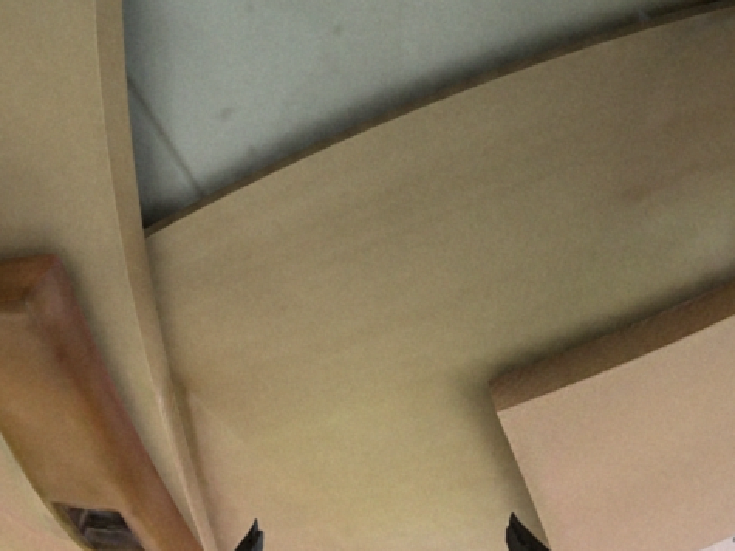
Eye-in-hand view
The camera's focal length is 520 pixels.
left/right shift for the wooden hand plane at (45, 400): 0.117 m to the left
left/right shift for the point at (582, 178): 0.068 m to the right
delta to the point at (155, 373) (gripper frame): 0.085 m to the left, 0.016 m up, 0.064 m forward
